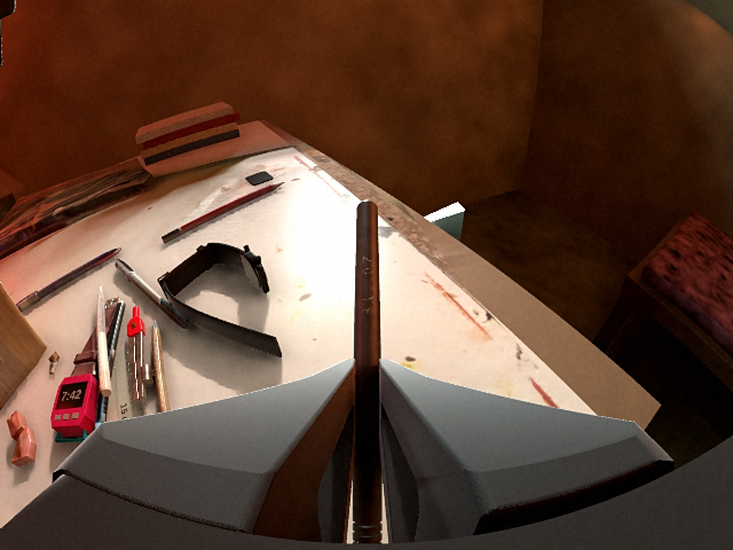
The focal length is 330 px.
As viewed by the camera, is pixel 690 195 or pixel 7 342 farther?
pixel 690 195

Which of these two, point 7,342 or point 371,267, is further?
point 7,342

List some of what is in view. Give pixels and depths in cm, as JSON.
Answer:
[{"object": "white pointed stick", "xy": [103, 366], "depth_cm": 16.8}, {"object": "black wristwatch", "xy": [174, 276], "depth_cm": 24.0}, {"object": "book", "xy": [202, 115], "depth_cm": 55.4}, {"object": "pink digital watch", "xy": [80, 421], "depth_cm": 13.6}, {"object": "reddish angular blocks", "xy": [31, 444], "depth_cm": 12.2}]

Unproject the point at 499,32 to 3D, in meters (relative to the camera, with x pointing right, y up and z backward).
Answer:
(0.687, 1.248, -1.290)

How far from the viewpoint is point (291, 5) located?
0.874m

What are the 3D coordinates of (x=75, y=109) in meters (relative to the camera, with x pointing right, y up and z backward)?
(-0.977, 0.554, -0.702)

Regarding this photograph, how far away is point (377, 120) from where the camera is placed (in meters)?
1.321

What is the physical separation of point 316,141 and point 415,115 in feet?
1.592

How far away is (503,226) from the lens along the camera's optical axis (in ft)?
5.559

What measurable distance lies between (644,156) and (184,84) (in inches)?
80.52

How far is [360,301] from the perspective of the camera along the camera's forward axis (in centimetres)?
10.2

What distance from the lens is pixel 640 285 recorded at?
2.349 feet

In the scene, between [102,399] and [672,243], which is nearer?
[102,399]

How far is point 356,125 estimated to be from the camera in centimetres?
129.1

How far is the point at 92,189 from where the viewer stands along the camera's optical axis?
40.8 centimetres

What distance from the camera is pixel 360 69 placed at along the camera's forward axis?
1.145 meters

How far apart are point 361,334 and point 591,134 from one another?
1988 millimetres

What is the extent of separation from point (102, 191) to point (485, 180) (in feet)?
6.230
